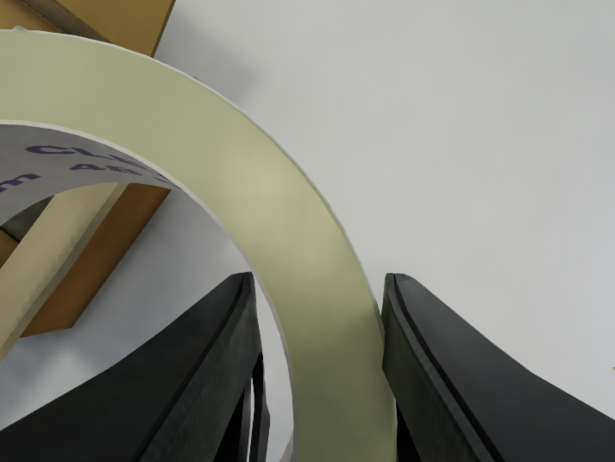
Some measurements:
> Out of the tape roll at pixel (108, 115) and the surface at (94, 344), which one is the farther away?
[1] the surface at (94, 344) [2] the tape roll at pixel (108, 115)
1
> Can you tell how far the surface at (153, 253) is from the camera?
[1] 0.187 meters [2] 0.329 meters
2
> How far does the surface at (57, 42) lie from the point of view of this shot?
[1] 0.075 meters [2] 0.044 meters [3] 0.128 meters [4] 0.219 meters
1
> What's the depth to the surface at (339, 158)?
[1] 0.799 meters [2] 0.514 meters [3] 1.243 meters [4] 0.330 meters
4
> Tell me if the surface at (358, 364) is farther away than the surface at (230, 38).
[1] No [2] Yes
1
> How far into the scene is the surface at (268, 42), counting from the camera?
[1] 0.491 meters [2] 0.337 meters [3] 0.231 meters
2
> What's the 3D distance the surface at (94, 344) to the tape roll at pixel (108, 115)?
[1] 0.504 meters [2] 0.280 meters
2
